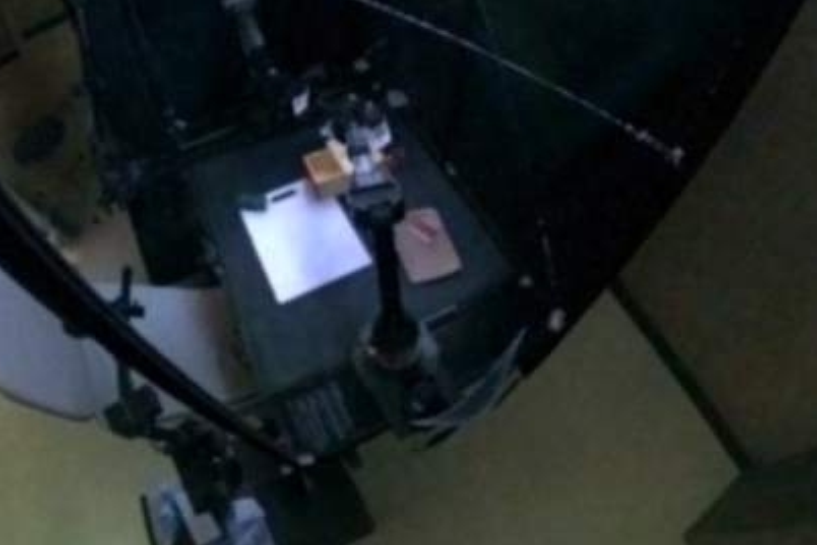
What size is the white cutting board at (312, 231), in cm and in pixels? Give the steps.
True span ≈ 28.0 cm
Opposite edges: (258, 256), (347, 216)
Apparent span = √((347 - 258)² + (256 - 216)²) = 98 px
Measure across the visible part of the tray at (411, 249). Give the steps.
True span ≈ 14.5 cm
Opposite edges: (400, 254), (446, 235)
Apparent span = √((446 - 400)² + (254 - 235)²) = 50 px
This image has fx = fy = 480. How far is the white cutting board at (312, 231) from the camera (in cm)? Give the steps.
Distance from the camera = focal length × true span / apparent span = 480 × 28.0 / 98 = 137.1 cm
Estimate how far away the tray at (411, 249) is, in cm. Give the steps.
Distance from the camera = focal length × true span / apparent span = 480 × 14.5 / 50 = 139.2 cm
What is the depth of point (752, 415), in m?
1.52
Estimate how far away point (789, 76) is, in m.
1.01
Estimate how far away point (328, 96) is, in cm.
166.6
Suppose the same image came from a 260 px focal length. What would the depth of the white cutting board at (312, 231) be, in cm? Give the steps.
Distance from the camera = focal length × true span / apparent span = 260 × 28.0 / 98 = 74.3 cm
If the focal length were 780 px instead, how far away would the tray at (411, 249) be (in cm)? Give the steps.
Distance from the camera = focal length × true span / apparent span = 780 × 14.5 / 50 = 226.2 cm
